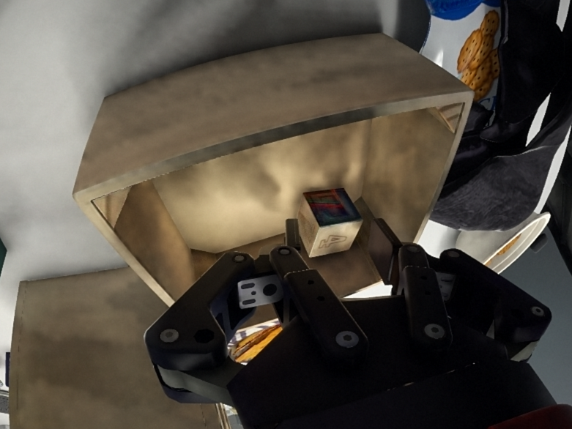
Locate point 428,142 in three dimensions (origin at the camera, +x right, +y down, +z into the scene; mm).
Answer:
(61, -31, 116)

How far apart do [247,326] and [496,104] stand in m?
0.20

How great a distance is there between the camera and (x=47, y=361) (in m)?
0.13

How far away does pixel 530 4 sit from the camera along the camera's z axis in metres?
0.09

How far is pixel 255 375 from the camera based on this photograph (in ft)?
0.22

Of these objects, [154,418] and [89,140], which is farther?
[154,418]

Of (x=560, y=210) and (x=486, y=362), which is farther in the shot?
(x=560, y=210)

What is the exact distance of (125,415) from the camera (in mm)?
122

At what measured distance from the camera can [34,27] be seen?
0.229ft

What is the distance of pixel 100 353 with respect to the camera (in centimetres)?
14.3

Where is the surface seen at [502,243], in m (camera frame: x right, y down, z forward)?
(0.226, 0.030, 0.259)

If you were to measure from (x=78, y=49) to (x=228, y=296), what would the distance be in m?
0.12

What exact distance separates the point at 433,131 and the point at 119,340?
0.20 metres

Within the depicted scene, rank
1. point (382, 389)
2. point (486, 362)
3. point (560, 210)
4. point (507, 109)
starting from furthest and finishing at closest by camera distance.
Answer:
point (560, 210)
point (507, 109)
point (382, 389)
point (486, 362)

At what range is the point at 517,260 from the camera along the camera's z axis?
4.517ft

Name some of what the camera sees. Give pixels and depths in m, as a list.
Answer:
- dark grey cloth (491, 155): 0.156 m
- wooden block (334, 221): 0.170 m

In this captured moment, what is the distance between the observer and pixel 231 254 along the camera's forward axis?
0.394 feet

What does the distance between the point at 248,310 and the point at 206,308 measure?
0.119ft
